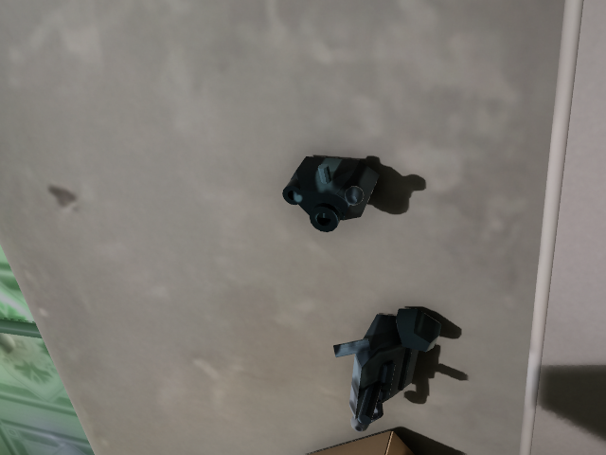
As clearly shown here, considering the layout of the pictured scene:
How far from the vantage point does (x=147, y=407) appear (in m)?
0.20

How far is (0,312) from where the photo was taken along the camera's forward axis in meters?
0.71

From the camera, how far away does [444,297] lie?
13.5cm

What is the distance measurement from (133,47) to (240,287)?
6.4 cm

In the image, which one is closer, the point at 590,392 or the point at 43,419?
the point at 590,392

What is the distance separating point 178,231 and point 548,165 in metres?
0.09

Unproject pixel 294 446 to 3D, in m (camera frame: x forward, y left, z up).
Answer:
(0.185, 0.003, -0.068)

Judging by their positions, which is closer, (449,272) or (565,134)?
(565,134)

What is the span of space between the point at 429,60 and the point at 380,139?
19 mm

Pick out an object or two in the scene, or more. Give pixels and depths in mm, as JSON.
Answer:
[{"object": "dark angular block", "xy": [381, 375], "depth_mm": 138}, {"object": "dark back block", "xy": [316, 191], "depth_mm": 115}]

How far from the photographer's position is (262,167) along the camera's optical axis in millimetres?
132

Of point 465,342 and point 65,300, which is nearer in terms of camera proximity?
point 465,342

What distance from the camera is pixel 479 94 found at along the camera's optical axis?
108 mm

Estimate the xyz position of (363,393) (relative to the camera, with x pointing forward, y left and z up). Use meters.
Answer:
(0.137, -0.014, -0.038)

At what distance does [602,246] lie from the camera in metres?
0.11

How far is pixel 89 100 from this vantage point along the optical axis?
13.7 cm

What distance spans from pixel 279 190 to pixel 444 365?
60 millimetres

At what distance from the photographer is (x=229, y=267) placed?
5.98 inches
